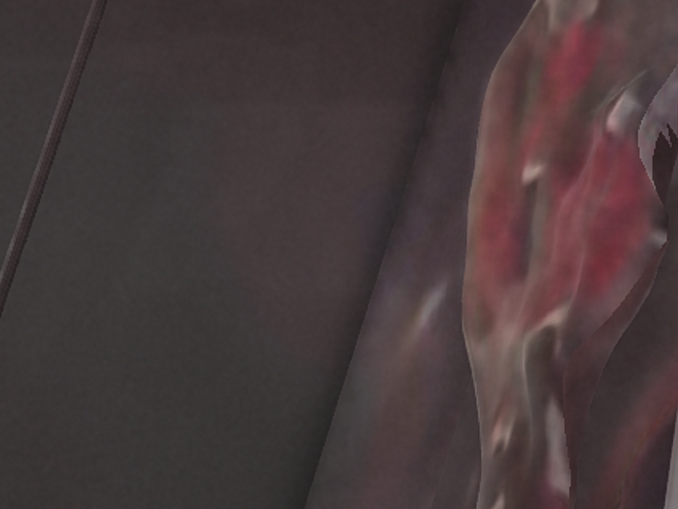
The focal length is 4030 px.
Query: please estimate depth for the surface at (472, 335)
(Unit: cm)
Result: 63.5
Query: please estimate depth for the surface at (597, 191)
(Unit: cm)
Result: 58.2
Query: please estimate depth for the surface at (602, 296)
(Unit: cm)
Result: 57.4
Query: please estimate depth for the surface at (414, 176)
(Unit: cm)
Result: 101.3
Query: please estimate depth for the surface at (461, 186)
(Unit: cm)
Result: 97.5
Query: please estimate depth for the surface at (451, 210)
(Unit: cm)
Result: 97.5
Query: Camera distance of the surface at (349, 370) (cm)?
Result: 100.4
